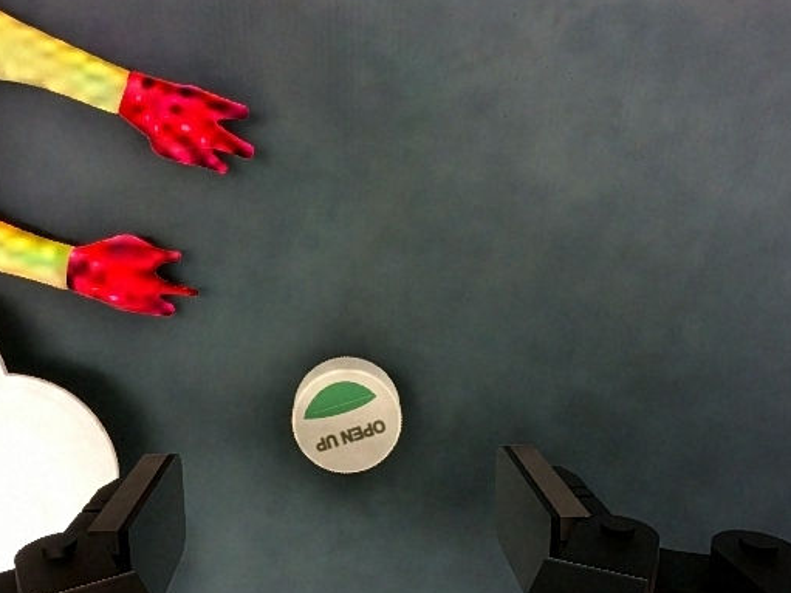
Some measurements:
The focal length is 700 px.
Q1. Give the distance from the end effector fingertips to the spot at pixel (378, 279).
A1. 7.4 centimeters

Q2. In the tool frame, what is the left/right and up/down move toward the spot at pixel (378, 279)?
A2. right by 1.2 centimeters / up by 3.8 centimeters

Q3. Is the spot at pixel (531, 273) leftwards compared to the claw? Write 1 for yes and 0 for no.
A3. 0

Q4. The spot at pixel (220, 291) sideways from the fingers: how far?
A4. left by 3.4 centimeters

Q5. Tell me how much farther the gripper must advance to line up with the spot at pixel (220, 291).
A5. 6.3 centimeters

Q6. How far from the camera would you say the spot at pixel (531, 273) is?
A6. 20.5 centimeters

